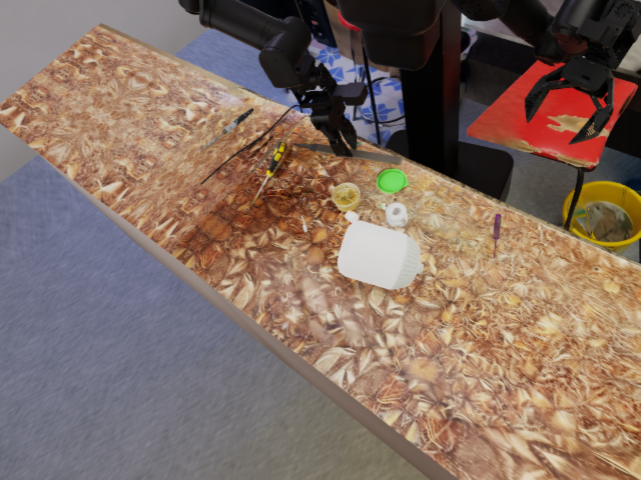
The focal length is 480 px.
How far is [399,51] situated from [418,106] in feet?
1.401

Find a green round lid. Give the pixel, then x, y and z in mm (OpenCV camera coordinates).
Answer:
(395, 181), at (190, -150, 1227)

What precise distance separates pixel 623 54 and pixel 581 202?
1.262 m

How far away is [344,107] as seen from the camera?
3.927 feet

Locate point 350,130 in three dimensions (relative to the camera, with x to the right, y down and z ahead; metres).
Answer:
(0.077, -0.287, 1.257)

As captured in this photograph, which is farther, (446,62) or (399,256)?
(446,62)

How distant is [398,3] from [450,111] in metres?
0.684

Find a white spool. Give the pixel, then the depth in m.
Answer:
(392,214), 1.148 m

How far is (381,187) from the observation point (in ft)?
3.995

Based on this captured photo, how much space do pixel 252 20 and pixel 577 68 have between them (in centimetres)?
65.4

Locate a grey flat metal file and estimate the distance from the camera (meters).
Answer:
(364,156), 1.279 meters

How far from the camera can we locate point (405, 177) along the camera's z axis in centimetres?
122.3

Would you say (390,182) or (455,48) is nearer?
(390,182)

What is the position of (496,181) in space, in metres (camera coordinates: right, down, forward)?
(0.743, -0.248, 2.033)

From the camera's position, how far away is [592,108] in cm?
159.4

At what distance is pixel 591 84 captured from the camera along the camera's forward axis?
0.899 metres

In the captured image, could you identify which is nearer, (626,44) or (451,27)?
(626,44)

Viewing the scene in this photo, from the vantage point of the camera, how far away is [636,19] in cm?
85.9

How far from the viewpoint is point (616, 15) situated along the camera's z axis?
0.858 metres

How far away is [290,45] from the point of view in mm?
1003
